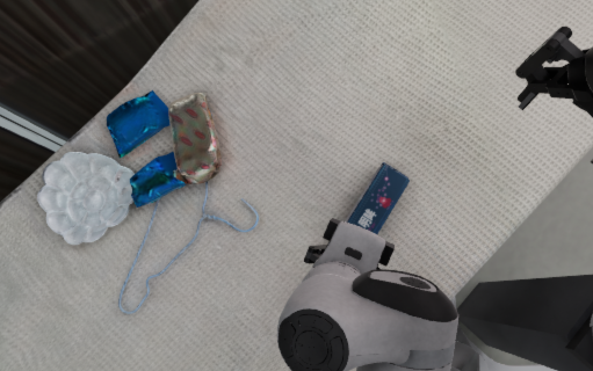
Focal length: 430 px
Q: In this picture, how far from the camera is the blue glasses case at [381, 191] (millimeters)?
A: 720 millimetres
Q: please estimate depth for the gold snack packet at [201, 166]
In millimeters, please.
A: 765 millimetres
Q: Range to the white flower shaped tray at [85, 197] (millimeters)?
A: 804 millimetres
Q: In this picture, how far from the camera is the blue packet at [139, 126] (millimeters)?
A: 809 millimetres
